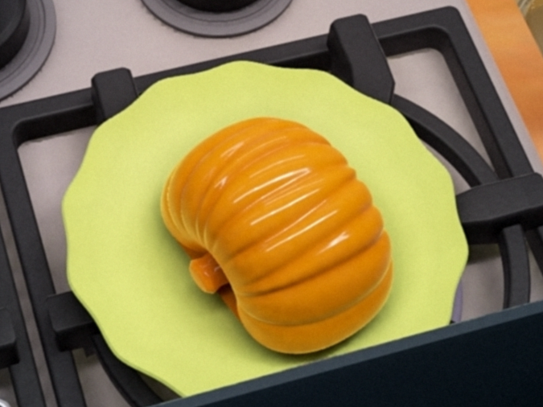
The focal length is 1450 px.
Input: I want the one farther from the camera, the surface at (513,2) or the surface at (420,276).
Output: My answer is the surface at (513,2).
Input: Next: the orange pumpkin located at (309,256) or the surface at (219,406), which is closer to the camera?
Output: The surface at (219,406), by the look of it.
Input: How far does the surface at (285,34) lie from the point of view of this shot?
Output: It's roughly 17.6 inches from the lens.
Input: Would the surface at (335,47) be more than 30 inches from the camera in this shot? Yes or no?
Output: No.
